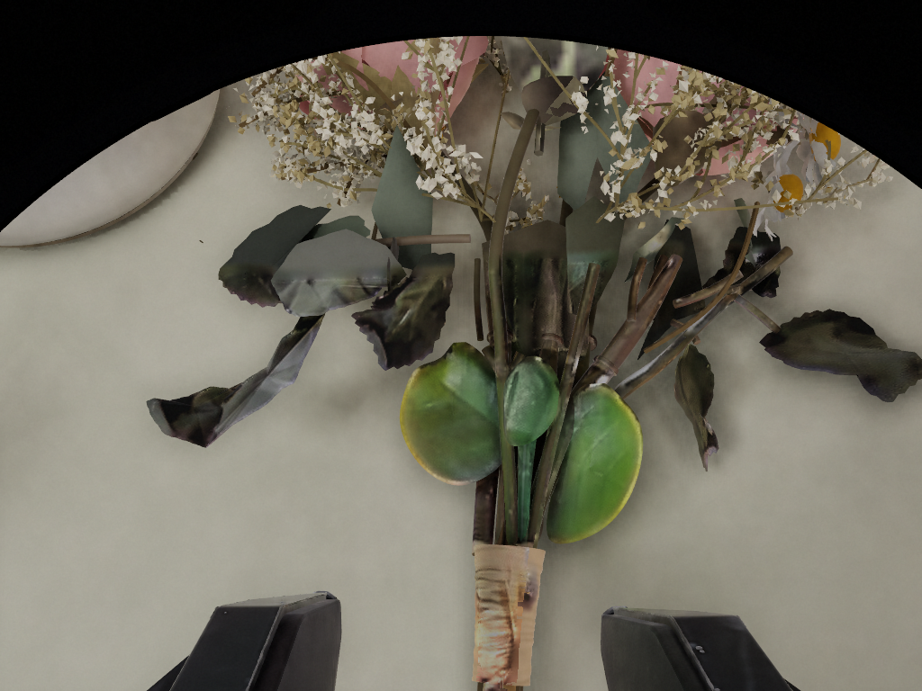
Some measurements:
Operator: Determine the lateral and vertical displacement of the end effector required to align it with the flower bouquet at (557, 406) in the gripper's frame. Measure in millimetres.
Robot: Right: 16 mm, up: 18 mm
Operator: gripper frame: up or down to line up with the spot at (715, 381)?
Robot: Up
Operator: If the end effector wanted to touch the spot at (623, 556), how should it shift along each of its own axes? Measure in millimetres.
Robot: Right: 30 mm, down: 14 mm, forward: 58 mm
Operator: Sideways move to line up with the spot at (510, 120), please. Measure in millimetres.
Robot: Right: 9 mm
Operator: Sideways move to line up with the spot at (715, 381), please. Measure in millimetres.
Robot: Right: 50 mm
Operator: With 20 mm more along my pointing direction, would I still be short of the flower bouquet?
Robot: Yes
